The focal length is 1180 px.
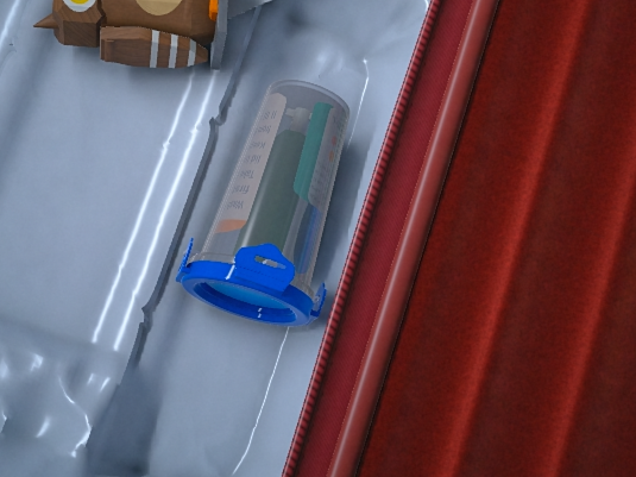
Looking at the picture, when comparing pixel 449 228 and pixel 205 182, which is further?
pixel 205 182

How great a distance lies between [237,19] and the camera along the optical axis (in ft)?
2.622

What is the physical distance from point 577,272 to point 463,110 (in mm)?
52

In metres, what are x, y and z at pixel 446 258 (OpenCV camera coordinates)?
(0.033, 0.005, 0.305)

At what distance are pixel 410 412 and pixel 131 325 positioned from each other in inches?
18.86

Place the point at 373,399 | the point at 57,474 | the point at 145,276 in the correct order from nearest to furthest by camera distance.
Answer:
the point at 373,399 < the point at 57,474 < the point at 145,276

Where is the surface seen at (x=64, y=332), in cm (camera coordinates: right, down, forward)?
(-16.1, 6.0, 75.8)

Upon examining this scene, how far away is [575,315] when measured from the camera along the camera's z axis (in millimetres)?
303

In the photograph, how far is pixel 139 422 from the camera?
2.498ft

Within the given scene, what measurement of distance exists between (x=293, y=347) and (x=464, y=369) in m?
0.484

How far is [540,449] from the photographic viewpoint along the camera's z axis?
0.973ft

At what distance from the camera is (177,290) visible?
0.774 metres

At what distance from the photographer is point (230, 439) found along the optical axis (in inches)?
30.44

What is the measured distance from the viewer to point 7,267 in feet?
2.489

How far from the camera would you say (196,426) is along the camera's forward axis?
771 mm

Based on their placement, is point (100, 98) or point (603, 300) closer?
point (603, 300)

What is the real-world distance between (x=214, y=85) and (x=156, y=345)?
17.6 centimetres
